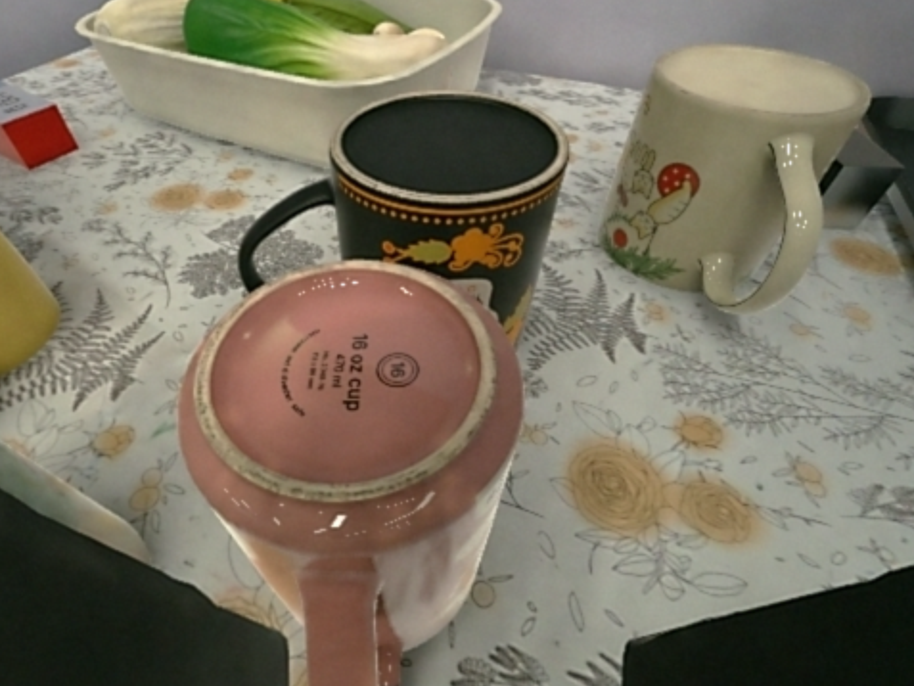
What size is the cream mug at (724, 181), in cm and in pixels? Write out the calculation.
Real size ≈ 14.6 cm
Endpoints: (686, 290), (773, 48)
Size in the image = √((773 − 686)² + (290 − 48)²) = 257 px
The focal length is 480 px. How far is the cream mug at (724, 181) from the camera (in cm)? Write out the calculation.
Depth = focal length × real size ÷ size in the image = 480 × 14.6 ÷ 257 = 27.3 cm
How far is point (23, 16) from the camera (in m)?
0.620
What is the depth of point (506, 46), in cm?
55.3
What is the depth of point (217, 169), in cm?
41.4
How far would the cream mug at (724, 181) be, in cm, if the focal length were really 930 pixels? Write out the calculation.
Depth = focal length × real size ÷ size in the image = 930 × 14.6 ÷ 257 = 52.8 cm
